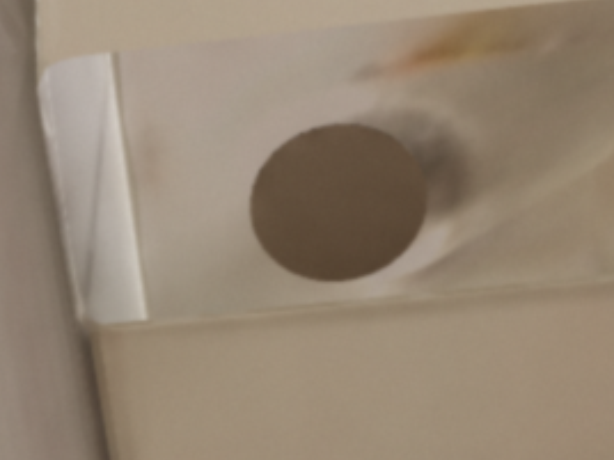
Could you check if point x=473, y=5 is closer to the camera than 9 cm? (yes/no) No.
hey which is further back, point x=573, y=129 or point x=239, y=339 Point x=573, y=129.
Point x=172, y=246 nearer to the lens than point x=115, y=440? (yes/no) No.
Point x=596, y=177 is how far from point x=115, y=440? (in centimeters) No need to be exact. 16 cm.
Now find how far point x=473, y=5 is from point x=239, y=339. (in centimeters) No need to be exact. 6 cm.
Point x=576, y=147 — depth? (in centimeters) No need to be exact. 32 cm.
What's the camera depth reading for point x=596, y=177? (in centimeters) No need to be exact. 32 cm.
